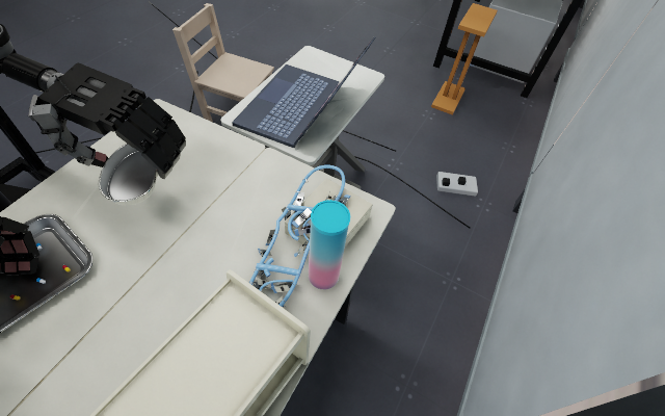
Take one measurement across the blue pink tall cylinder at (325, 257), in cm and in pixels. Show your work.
Physical size ≈ 6.2 cm
Edges: (309, 255), (341, 259)
Size in pixels = √((341 − 309)² + (259 − 255)²) = 32 px
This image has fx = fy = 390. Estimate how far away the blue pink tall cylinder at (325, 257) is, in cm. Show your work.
Depth = focal length × physical size ÷ size in pixels = 390 × 6.2 ÷ 32 = 75.6 cm
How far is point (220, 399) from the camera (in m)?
0.55
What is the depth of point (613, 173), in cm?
90.9
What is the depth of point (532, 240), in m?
1.31
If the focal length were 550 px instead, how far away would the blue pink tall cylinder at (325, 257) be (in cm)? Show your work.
Depth = focal length × physical size ÷ size in pixels = 550 × 6.2 ÷ 32 = 106.6 cm
